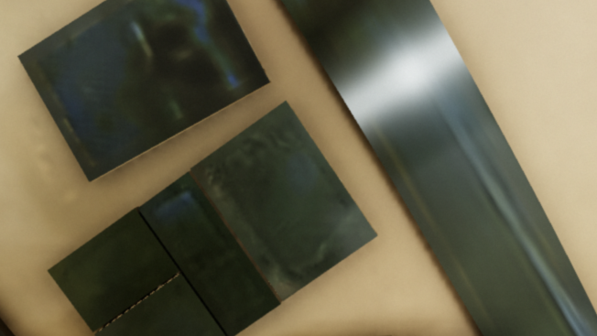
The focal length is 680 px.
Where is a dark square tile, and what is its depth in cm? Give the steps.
Location: (287, 244)
Opposite edges: (238, 133), (331, 267)
Span in pixels = √((331 - 238)² + (267 - 133)²) = 163 px
Actual span ≈ 2.9 cm
Distance = focal length × actual span / span in pixels = 680 × 2.9 / 163 = 12.1 cm
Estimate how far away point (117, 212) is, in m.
0.123
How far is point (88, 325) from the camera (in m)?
0.123
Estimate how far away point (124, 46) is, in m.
0.116
